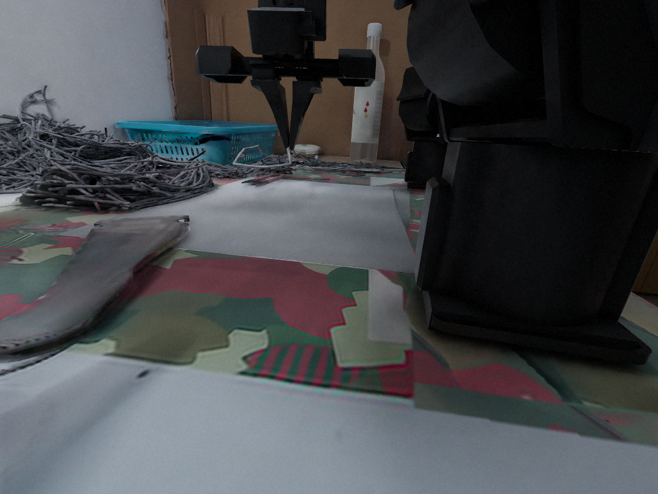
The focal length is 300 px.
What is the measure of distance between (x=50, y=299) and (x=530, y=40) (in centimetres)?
16.5

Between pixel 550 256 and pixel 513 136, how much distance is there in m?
0.04

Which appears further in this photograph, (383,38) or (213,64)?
(383,38)

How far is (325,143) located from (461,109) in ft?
2.15

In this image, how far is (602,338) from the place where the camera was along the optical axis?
0.311 feet

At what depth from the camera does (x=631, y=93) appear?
6.2 centimetres

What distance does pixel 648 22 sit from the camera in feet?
0.19

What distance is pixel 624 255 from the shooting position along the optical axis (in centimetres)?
9.7

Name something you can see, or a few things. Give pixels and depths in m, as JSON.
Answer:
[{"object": "translucent grey strip", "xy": [119, 253], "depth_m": 0.148}, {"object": "tangled grey strands", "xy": [320, 163], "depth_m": 0.599}, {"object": "translucent bottle", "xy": [371, 101], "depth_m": 0.642}]

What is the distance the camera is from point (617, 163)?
0.266 feet

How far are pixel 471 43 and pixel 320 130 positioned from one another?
713mm

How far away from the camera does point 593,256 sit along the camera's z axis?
90mm

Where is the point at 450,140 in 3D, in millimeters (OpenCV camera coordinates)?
(56, -49, 141)

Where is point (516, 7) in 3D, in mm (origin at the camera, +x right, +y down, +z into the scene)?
(43, -55, 70)

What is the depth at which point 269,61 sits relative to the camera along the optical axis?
0.31m

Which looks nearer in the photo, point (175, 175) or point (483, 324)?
point (483, 324)

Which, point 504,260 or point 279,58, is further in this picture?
point 279,58

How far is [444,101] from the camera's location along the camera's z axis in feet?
0.45
